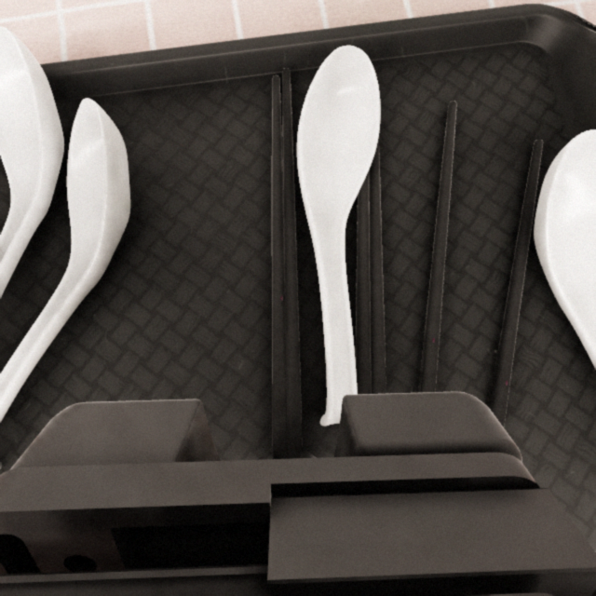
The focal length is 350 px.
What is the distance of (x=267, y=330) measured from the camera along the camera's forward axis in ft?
0.534

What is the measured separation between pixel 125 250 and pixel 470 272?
165 millimetres

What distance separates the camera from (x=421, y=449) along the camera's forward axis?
41mm

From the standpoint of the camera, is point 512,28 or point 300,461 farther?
point 512,28

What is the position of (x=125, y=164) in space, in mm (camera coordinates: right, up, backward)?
(-72, 56, -148)

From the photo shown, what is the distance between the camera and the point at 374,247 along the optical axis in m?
0.164

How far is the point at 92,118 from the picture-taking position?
15.2 centimetres

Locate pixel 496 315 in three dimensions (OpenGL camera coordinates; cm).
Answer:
(9.3, -0.8, -16.5)

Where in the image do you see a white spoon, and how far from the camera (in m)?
[95, 203], 0.166 m

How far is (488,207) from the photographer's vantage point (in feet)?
0.570

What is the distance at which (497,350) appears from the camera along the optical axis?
163mm

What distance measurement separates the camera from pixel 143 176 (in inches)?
6.83

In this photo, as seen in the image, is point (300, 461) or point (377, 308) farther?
point (377, 308)

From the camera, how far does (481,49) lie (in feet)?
0.615

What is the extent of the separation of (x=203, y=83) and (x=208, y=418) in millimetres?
166

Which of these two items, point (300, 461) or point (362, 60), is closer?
point (300, 461)

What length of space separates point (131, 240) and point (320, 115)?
10.6 centimetres

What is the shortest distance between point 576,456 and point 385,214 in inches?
5.44
